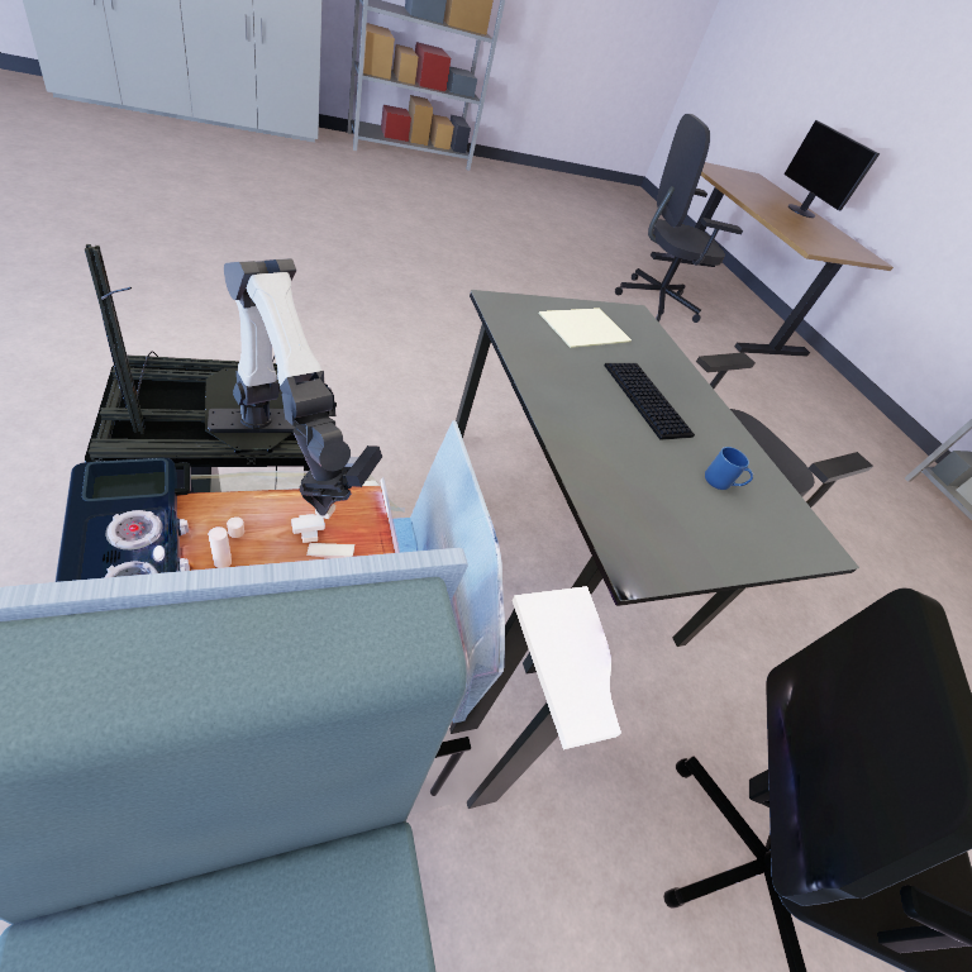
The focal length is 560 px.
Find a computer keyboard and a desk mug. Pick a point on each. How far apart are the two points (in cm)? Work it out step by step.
Computer keyboard: pixel (637, 382), depth ≈ 179.1 cm
Desk mug: pixel (729, 472), depth ≈ 149.9 cm
Difference across the image ≈ 34.1 cm
Depth difference = 179.1 - 149.9 = 29.2 cm
Distance = sqrt(difference across the image^2 + depth difference^2) = sqrt(34.1^2 + 29.2^2) = 44.9 cm
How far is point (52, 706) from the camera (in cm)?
57.7
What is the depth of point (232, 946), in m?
0.906
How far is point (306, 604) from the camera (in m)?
0.724
